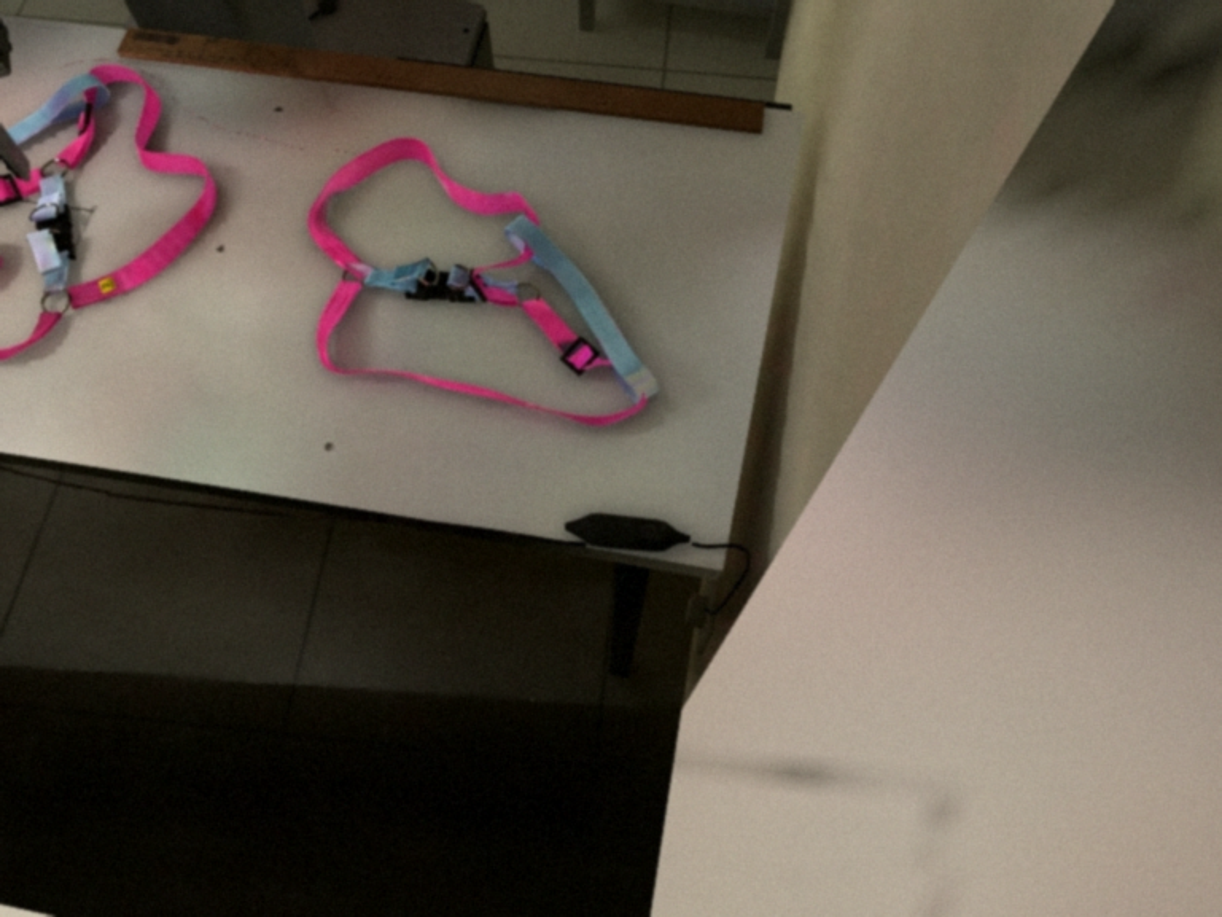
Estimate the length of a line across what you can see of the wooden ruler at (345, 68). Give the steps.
Actual size ≈ 61.3 cm
Edge pixels: (120, 41), (763, 118)
Apparent size = √((763 − 120)² + (118 − 41)²) = 648 px
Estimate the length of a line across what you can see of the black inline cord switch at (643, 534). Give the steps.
Actual size ≈ 9.1 cm
Edge pixels: (564, 526), (690, 540)
Apparent size = √((690 − 564)² + (540 − 526)²) = 127 px
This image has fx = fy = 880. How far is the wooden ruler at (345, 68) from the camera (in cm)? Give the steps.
Depth = focal length × actual size / apparent size = 880 × 61.3 / 648 = 83.2 cm
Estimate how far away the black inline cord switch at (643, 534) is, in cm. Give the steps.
Depth = focal length × actual size / apparent size = 880 × 9.1 / 127 = 63.1 cm
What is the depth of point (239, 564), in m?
1.400
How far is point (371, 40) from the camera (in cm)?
129.8
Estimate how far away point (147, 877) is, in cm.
121.6
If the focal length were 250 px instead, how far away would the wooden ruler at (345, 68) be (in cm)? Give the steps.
Depth = focal length × actual size / apparent size = 250 × 61.3 / 648 = 23.6 cm
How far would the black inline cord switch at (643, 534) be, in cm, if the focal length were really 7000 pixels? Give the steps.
Depth = focal length × actual size / apparent size = 7000 × 9.1 / 127 = 501.6 cm
